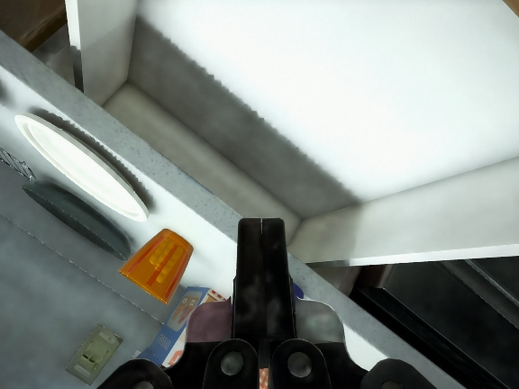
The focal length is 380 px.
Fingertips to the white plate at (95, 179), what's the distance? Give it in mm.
436 mm.
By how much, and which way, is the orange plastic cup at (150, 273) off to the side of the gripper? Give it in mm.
Left by 127 mm.
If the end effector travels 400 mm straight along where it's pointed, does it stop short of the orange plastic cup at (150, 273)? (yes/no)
No.
